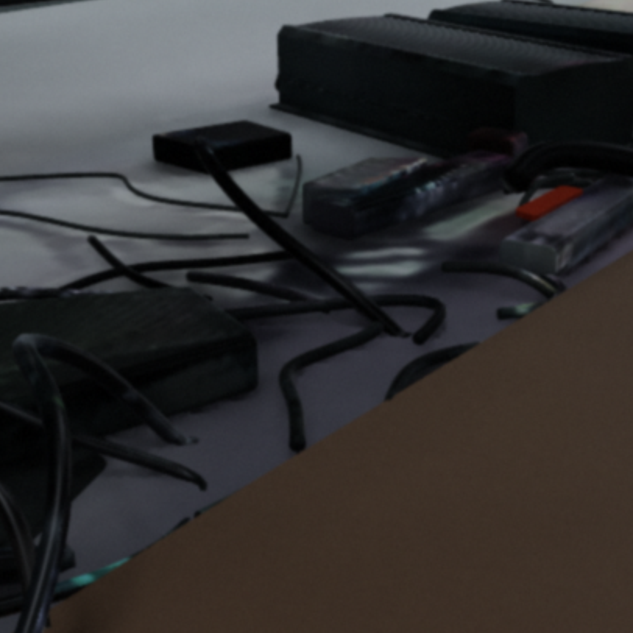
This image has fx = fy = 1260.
Query: Seen from the camera, which is farther off, the point at x=320, y=97 or the point at x=215, y=176?
Result: the point at x=320, y=97
Query: Looking at this photo, what's the depth of the point at x=406, y=192 in mm?
Result: 663 millimetres
Query: How far from the camera would you say the point at x=596, y=39 is in mm?
Result: 905 millimetres
Query: Which has the larger depth value, the point at x=560, y=619 or the point at x=329, y=195?
Result: the point at x=329, y=195
Query: Give the depth of the point at x=616, y=250 relative to the camera. (Unit: mm)
Result: 628 millimetres
Query: Find the real distance, not the image one, between the point at x=616, y=250 and the point at x=406, y=192. (Unit: mm)
Result: 114 millimetres
